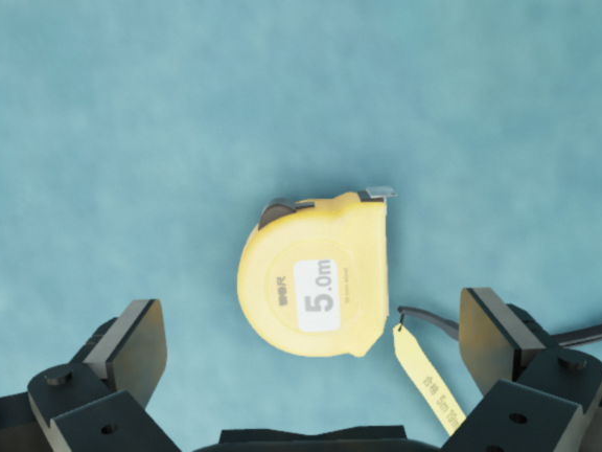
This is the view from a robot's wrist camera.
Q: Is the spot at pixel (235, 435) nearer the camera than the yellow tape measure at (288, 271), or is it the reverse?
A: the spot at pixel (235, 435)
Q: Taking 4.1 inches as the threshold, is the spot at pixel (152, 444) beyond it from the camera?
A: no
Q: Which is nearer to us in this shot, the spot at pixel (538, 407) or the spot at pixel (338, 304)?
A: the spot at pixel (538, 407)
